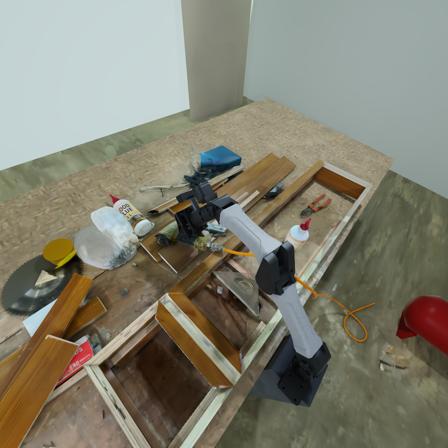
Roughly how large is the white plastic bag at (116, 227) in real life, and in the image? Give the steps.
Actual size ~ 18.5 cm
Endpoints: (98, 209), (134, 245)
Size in pixels = sqrt((134 - 98)**2 + (245 - 209)**2) = 51 px
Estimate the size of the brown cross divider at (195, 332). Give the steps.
Actual size ~ 30.1 cm
Endpoints: (164, 295), (236, 382)
Size in pixels = sqrt((236 - 164)**2 + (382 - 295)**2) = 113 px
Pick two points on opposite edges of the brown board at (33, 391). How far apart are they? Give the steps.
Actual size ~ 9.3 cm
Endpoints: (15, 381), (47, 400)
Size in pixels = sqrt((47 - 15)**2 + (400 - 381)**2) = 37 px
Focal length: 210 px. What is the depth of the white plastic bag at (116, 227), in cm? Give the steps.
Depth = focal length * actual size / size in pixels = 210 * 18.5 / 51 = 76.2 cm
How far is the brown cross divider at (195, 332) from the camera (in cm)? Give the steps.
Depth = focal length * actual size / size in pixels = 210 * 30.1 / 113 = 55.9 cm
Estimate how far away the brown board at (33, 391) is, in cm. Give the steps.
Depth = focal length * actual size / size in pixels = 210 * 9.3 / 37 = 52.8 cm
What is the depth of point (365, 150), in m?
1.604
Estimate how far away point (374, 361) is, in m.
1.442
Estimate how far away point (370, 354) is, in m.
1.467
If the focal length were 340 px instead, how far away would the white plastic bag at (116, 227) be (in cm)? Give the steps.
Depth = focal length * actual size / size in pixels = 340 * 18.5 / 51 = 123.3 cm
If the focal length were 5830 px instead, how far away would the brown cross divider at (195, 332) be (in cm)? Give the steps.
Depth = focal length * actual size / size in pixels = 5830 * 30.1 / 113 = 1552.9 cm
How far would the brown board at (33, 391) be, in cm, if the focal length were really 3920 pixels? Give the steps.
Depth = focal length * actual size / size in pixels = 3920 * 9.3 / 37 = 985.3 cm
